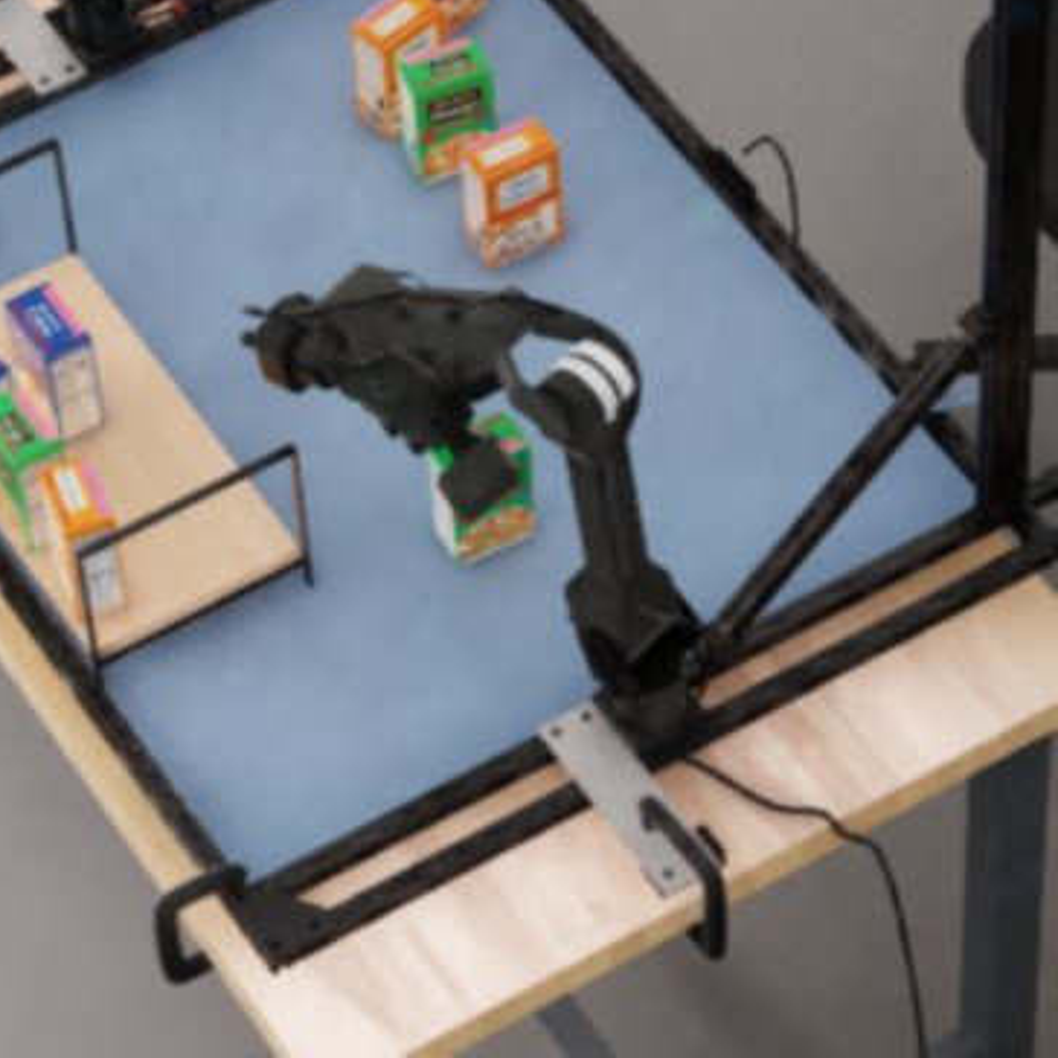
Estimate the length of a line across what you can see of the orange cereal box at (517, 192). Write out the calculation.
True span ≈ 8.4 cm
Edges: (465, 197), (560, 188)
Span in pixels = √((560 - 465)² + (197 - 188)²) = 95 px
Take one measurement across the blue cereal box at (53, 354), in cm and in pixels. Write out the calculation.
True span ≈ 14.2 cm
Edges: (41, 285), (69, 444)
Span in pixels = √((69 - 41)² + (444 - 285)²) = 161 px
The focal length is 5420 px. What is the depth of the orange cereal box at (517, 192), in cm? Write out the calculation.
Distance = focal length × true span / span in pixels = 5420 × 8.4 / 95 = 479.2 cm
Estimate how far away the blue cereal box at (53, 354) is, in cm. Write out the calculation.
Distance = focal length × true span / span in pixels = 5420 × 14.2 / 161 = 478.0 cm
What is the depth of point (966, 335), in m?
4.33
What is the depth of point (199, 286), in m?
4.77
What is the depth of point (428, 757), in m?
4.43
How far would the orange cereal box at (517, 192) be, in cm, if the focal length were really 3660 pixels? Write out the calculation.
Distance = focal length × true span / span in pixels = 3660 × 8.4 / 95 = 323.6 cm
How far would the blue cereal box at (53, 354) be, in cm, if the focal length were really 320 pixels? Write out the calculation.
Distance = focal length × true span / span in pixels = 320 × 14.2 / 161 = 28.2 cm
